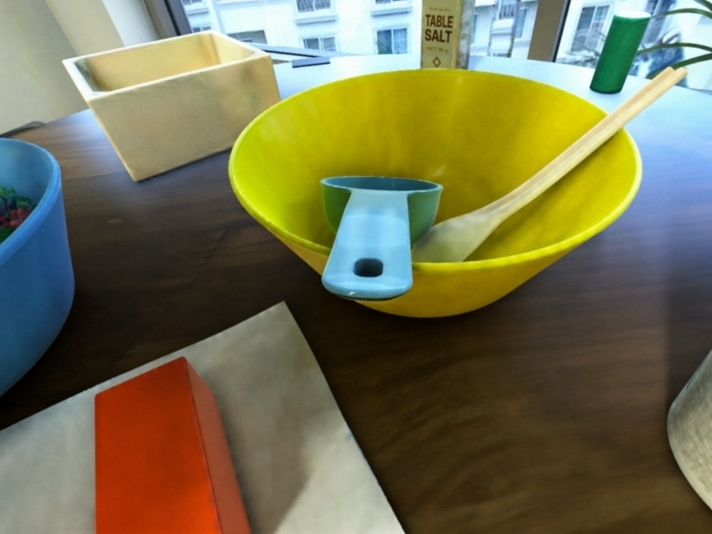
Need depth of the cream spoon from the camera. 170 mm
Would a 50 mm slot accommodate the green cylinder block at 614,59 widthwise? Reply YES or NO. YES
